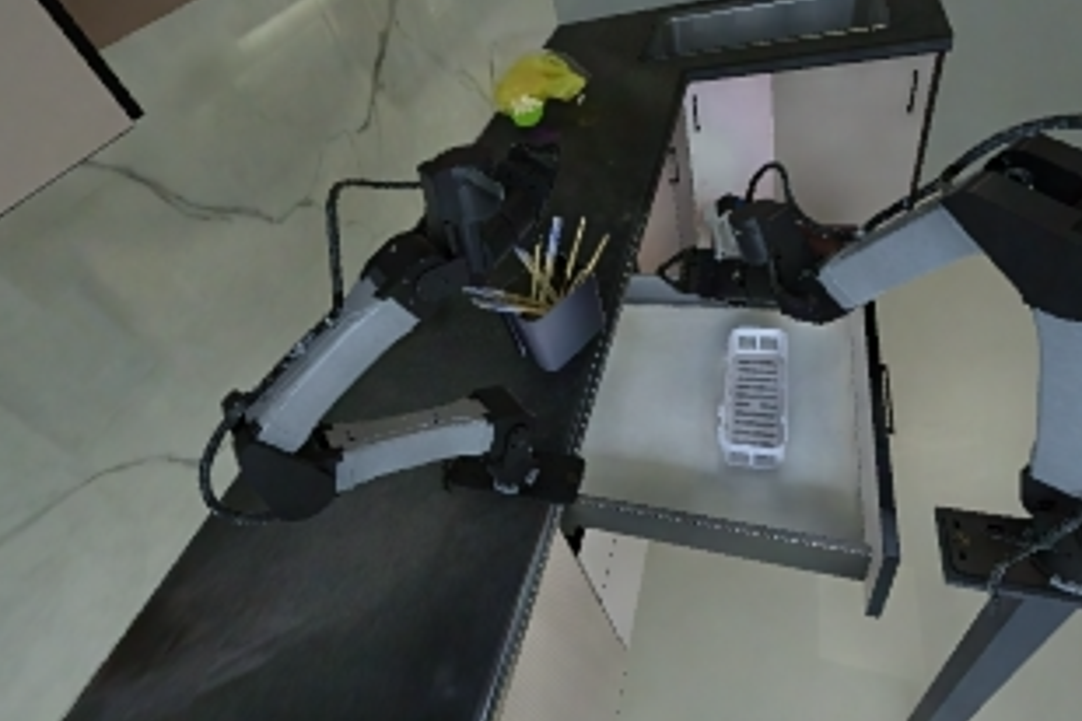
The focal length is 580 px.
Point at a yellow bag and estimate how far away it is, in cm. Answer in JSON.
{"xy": [541, 64], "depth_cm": 182.6}
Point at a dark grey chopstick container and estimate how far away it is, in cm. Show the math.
Location: (537, 337)
Opposite edges: (516, 349), (598, 295)
Size in pixels = √((598 − 516)² + (349 − 295)²) = 98 px
True size ≈ 16.6 cm
Distance = focal length × true size ÷ size in pixels = 580 × 16.6 ÷ 98 = 98.2 cm
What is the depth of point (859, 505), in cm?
88.0
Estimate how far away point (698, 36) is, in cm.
198.7
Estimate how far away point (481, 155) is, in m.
0.551
